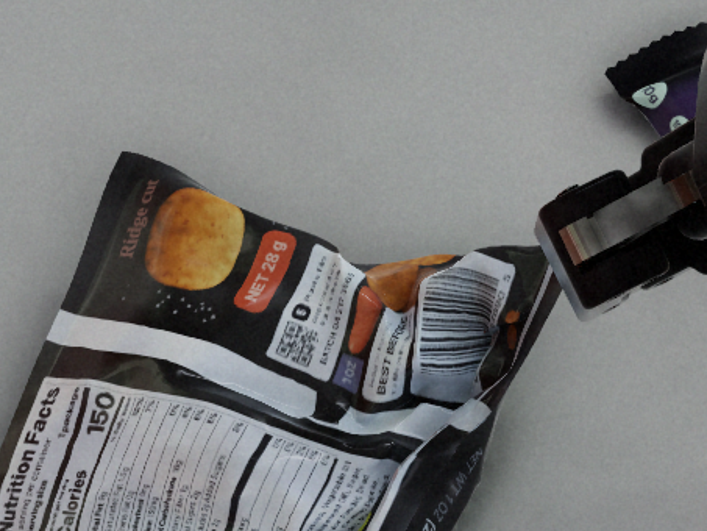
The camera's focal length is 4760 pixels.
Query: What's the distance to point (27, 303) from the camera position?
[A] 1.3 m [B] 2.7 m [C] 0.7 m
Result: A
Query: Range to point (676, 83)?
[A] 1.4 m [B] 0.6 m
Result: A
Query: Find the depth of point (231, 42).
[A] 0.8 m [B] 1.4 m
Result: B
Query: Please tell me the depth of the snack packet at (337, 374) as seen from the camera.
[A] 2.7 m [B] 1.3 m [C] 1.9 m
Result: B
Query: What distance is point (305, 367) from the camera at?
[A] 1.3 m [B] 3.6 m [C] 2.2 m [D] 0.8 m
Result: A
